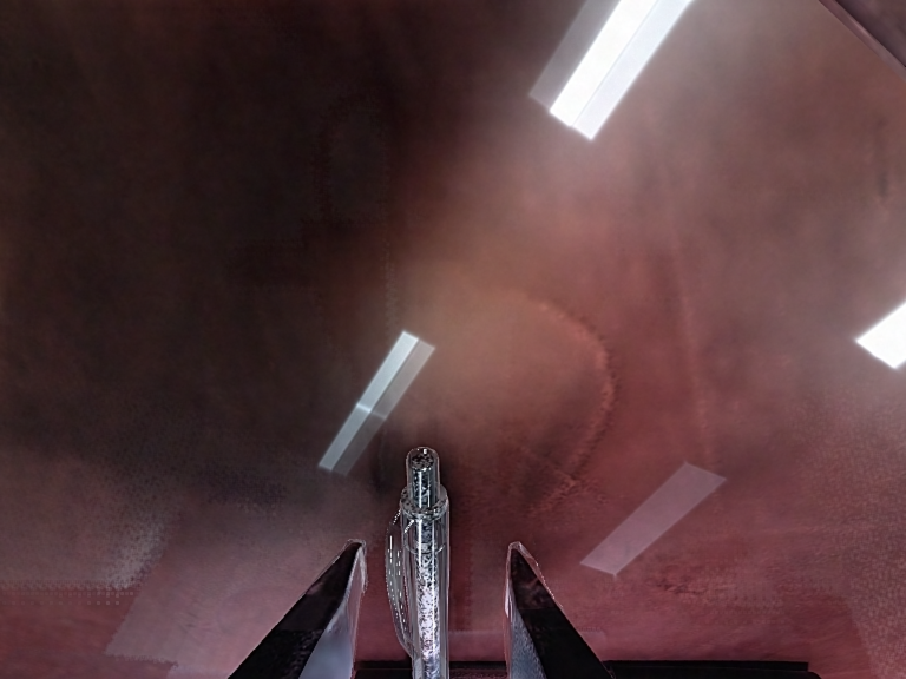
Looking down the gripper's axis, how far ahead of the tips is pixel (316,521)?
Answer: ~1.2 cm
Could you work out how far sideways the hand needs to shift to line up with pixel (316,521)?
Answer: 2.9 cm to the left
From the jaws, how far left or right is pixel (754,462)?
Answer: 6.5 cm to the right
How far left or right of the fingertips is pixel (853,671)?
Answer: 12.2 cm to the right
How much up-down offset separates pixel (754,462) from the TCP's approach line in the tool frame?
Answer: 2.4 cm up
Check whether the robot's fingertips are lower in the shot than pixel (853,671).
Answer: no
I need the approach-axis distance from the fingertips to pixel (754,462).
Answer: ~0.5 cm
